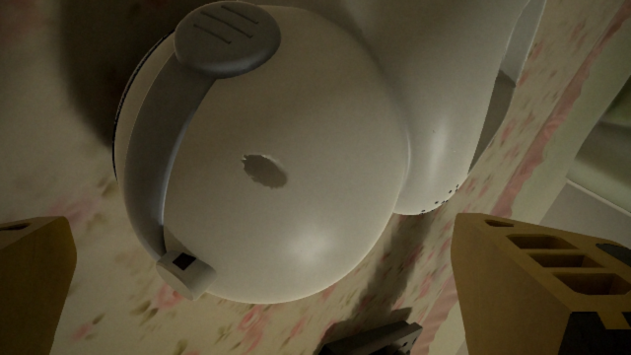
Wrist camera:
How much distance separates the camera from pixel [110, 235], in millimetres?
Approximately 229 millimetres.
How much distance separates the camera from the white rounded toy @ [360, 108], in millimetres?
Approximately 160 millimetres.
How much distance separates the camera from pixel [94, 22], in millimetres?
Approximately 172 millimetres.
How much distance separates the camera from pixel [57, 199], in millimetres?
Approximately 198 millimetres.
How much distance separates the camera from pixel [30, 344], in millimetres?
Approximately 131 millimetres.
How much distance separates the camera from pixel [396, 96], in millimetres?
Approximately 176 millimetres.
